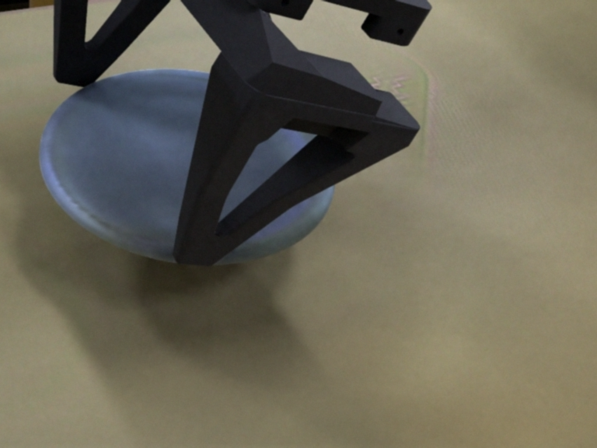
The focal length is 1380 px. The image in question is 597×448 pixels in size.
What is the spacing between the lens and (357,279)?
0.49 meters

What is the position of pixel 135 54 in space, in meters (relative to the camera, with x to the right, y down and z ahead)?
(-0.068, -0.070, 0.572)

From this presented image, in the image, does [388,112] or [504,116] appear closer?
[388,112]

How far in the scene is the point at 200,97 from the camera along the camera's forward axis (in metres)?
0.49

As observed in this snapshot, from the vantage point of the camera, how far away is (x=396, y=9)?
0.39m

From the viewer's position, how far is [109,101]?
47.8cm

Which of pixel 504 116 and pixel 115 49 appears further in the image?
pixel 504 116

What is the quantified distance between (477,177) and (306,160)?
153 mm

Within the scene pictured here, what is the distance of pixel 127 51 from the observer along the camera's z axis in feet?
1.88

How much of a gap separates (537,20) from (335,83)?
30.1 centimetres

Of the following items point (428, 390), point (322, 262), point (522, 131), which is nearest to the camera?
point (428, 390)

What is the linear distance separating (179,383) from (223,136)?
0.332 ft

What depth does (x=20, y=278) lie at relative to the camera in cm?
46.2

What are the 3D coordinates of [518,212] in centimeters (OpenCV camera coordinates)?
(8.5, -0.4, 53.5)

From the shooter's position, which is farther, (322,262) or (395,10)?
(322,262)

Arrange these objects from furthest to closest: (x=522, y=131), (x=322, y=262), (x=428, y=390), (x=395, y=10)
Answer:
1. (x=522, y=131)
2. (x=322, y=262)
3. (x=428, y=390)
4. (x=395, y=10)

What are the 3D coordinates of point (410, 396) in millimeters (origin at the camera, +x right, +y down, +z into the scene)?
(36, 56, 452)

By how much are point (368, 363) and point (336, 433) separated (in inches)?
1.34

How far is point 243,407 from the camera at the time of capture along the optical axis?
435 millimetres

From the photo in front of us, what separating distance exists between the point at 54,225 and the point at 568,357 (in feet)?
0.61

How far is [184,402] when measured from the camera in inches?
17.05

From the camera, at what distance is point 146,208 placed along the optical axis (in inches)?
17.29

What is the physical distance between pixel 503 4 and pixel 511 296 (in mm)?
204
